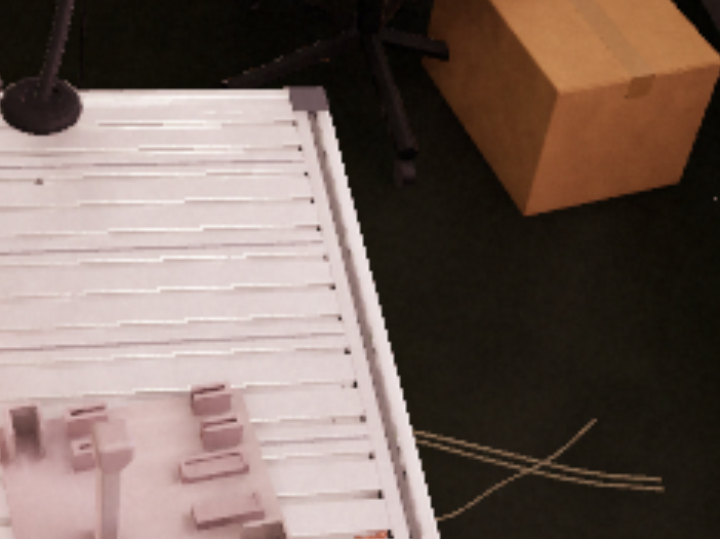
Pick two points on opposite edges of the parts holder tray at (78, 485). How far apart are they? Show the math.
Actual size ≈ 21.6 cm
Edges: (12, 528), (270, 476)
Size in the image = √((270 - 12)² + (528 - 476)²) = 263 px
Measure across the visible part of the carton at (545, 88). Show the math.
Actual size ≈ 45.0 cm
Edges: (471, 138), (673, 3)
Size in the image = √((673 - 471)² + (138 - 3)²) = 243 px
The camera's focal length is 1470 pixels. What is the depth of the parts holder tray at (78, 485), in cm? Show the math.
Distance from the camera = focal length × actual size / size in the image = 1470 × 21.6 / 263 = 120.7 cm
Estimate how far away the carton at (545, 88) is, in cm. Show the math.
Distance from the camera = focal length × actual size / size in the image = 1470 × 45.0 / 243 = 272.2 cm
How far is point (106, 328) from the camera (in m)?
1.36
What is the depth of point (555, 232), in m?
2.69
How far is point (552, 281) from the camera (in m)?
2.60
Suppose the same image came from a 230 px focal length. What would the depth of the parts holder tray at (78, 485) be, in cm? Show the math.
Distance from the camera = focal length × actual size / size in the image = 230 × 21.6 / 263 = 18.9 cm
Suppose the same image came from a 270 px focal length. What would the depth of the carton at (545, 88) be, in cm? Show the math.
Distance from the camera = focal length × actual size / size in the image = 270 × 45.0 / 243 = 50.0 cm
